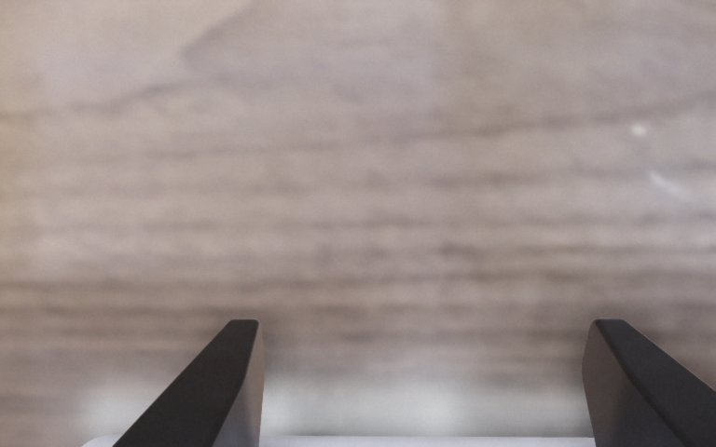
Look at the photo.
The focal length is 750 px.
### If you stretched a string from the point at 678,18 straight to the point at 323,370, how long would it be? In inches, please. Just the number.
3.3

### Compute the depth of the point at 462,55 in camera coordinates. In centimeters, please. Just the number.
12.4

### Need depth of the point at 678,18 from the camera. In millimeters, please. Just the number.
124

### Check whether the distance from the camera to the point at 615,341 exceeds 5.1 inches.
no

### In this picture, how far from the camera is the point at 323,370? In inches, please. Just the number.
4.8

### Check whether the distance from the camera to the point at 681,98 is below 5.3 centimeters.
no

